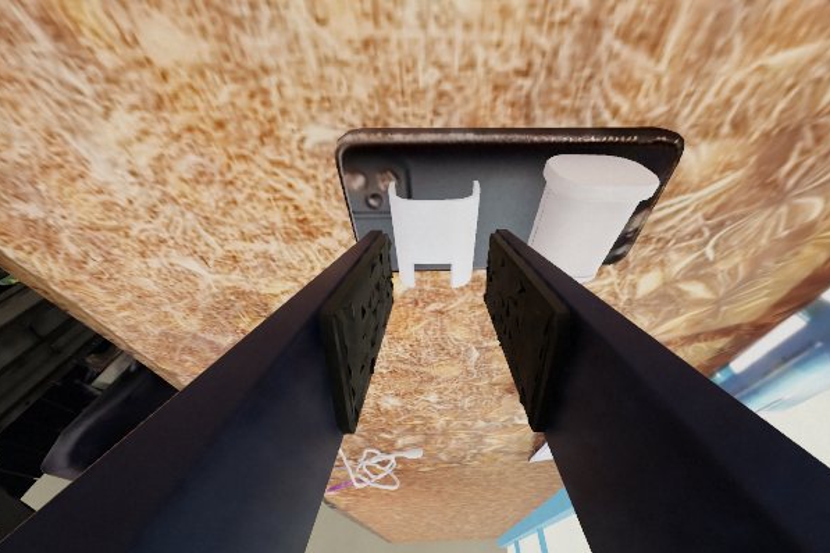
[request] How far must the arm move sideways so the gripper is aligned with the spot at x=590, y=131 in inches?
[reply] Right 2.8 inches.
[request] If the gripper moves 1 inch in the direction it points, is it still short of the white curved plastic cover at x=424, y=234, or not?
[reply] Yes.
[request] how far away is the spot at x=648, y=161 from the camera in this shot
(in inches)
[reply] 5.1 inches.
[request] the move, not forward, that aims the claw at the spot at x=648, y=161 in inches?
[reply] Right 4.1 inches and up 1.3 inches.
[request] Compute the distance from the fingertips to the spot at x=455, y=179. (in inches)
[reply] 2.6 inches.
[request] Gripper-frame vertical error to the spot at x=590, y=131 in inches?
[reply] Up 1.8 inches.
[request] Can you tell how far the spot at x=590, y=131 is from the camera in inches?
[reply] 4.8 inches.
